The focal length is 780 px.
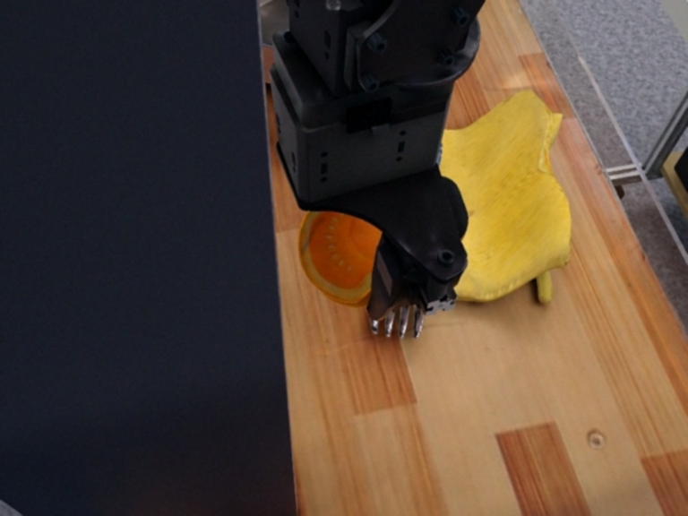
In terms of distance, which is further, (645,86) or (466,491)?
(645,86)

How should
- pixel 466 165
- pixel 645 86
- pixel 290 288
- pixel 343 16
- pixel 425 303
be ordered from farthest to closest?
pixel 645 86 > pixel 466 165 > pixel 290 288 > pixel 425 303 > pixel 343 16

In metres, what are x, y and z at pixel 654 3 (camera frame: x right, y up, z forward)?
(0.559, 0.459, 1.401)

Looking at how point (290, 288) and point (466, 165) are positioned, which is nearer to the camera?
point (290, 288)

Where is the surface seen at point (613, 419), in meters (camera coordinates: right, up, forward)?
(0.126, -0.075, 0.363)

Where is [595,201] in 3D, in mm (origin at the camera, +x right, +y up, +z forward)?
(138, 31, 427)

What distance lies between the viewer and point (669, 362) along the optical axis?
37.9cm

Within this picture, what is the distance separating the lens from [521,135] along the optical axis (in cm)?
40.5

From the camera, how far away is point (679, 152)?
1110 millimetres

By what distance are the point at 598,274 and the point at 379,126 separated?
227 millimetres

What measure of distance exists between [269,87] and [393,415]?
212mm

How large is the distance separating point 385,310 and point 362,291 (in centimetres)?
2.2

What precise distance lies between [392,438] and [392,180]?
0.152 m

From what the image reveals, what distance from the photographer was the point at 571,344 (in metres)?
0.382

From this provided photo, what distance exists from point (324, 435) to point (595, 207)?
19.5cm

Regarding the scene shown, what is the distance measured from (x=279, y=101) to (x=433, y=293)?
0.076 m

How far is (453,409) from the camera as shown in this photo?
362mm

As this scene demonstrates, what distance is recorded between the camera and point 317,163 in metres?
0.225

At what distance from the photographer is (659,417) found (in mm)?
364

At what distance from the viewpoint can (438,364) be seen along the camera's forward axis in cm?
37.4

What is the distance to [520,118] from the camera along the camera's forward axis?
16.13 inches

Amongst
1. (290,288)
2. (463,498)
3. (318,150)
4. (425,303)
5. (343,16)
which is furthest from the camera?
(290,288)

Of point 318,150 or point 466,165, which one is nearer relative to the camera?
point 318,150
